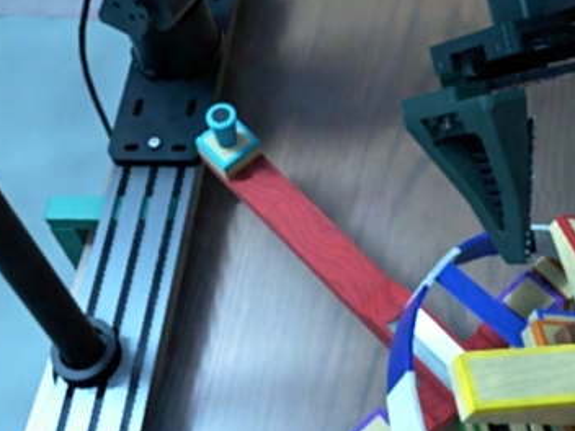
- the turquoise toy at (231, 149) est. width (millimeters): 34
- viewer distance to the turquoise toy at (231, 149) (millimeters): 800
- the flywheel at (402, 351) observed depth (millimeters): 619
